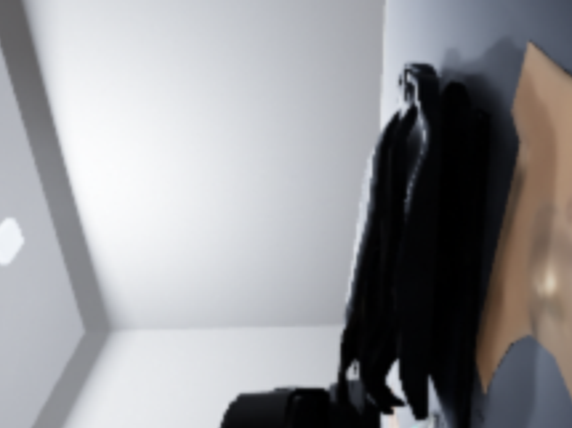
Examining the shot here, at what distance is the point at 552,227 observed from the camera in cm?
25.7

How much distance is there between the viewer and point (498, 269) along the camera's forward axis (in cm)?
35.5

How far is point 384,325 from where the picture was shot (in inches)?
18.05

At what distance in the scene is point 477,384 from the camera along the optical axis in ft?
1.428

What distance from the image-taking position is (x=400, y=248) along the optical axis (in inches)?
15.58

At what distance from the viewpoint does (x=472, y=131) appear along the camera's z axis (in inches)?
14.66

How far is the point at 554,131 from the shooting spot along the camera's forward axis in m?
0.244
